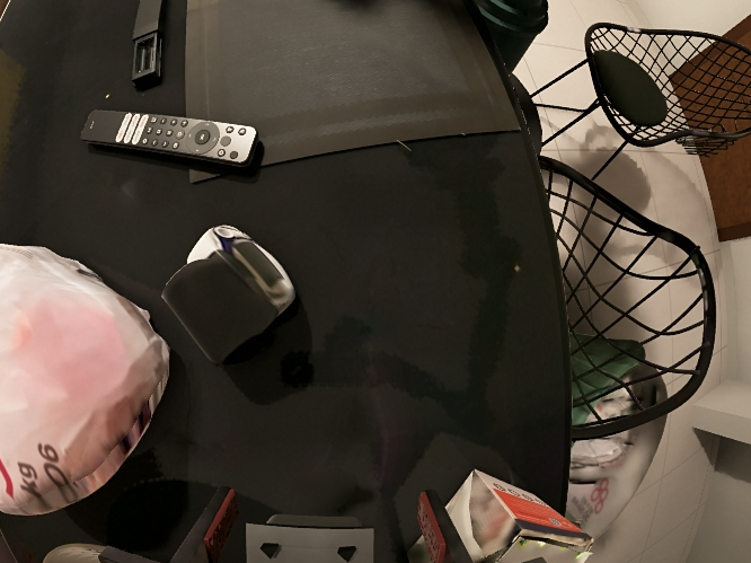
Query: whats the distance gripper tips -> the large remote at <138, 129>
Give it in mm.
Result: 336 millimeters.
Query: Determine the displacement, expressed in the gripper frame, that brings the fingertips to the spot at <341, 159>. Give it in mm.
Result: Right by 6 millimeters / up by 211 millimeters / forward by 147 millimeters.
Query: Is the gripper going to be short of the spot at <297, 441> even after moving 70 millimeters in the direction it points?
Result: Yes.
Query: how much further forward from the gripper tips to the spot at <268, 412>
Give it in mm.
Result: 134 millimeters.
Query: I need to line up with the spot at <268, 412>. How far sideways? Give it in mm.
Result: Left by 54 millimeters.
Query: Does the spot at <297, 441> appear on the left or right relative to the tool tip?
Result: Left.
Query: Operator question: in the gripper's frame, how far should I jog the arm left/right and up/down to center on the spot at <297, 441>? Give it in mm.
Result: Left by 31 millimeters / down by 30 millimeters.
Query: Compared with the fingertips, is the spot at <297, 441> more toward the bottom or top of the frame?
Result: Top.
